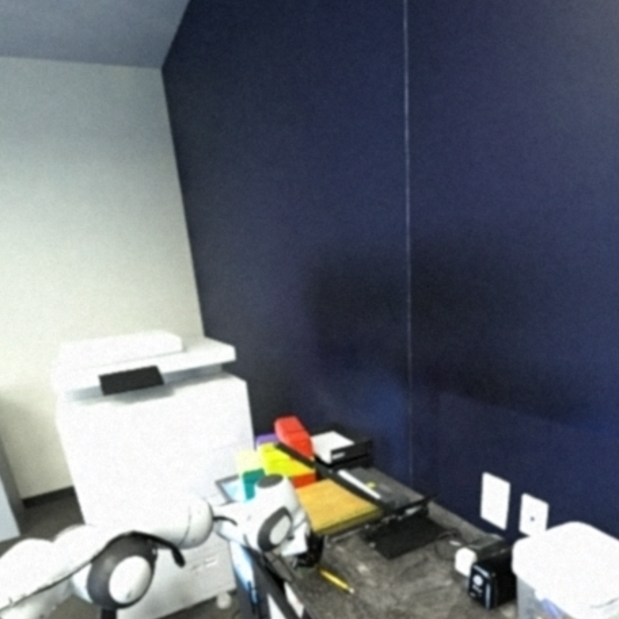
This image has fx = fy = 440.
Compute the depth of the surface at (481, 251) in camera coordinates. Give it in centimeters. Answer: around 126cm
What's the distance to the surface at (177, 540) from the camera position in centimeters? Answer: around 70cm
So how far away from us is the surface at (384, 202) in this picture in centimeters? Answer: around 160cm
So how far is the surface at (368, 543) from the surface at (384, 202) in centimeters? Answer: around 110cm
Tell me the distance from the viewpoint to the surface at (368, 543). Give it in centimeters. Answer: around 122cm
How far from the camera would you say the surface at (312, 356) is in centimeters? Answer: around 216cm
